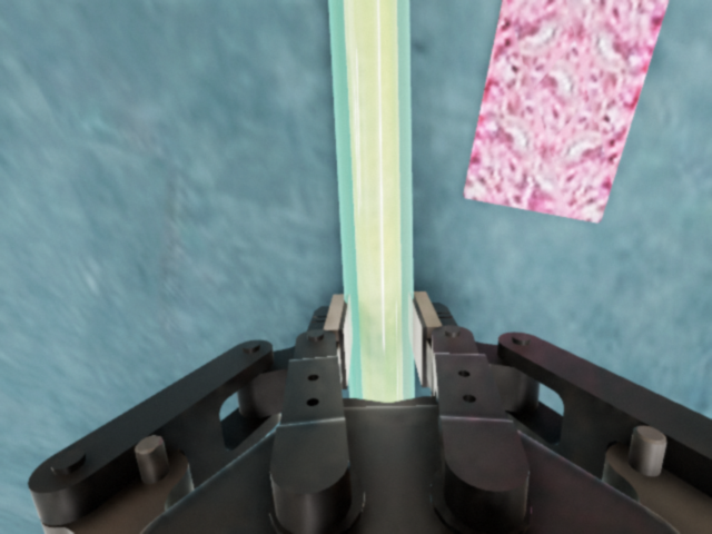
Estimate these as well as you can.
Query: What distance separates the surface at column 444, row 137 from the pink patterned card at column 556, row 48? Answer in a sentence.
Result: The pink patterned card at column 556, row 48 lies at a distance from the surface at column 444, row 137 of about 1.9in.
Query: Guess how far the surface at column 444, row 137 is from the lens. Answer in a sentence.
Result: Relative to the camera, the surface at column 444, row 137 sits at a depth of 5.8in.
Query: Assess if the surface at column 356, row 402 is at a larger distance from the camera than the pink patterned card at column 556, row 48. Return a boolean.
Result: False
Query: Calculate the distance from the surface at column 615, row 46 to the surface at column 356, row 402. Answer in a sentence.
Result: The real-world distance between the surface at column 615, row 46 and the surface at column 356, row 402 is approximately 6.0in.
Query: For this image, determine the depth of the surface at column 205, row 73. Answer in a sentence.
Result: In camera coordinates, the surface at column 205, row 73 has a depth of 5.6in.
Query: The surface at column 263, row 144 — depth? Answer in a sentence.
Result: Measured from the camera, the surface at column 263, row 144 is 5.9in away.
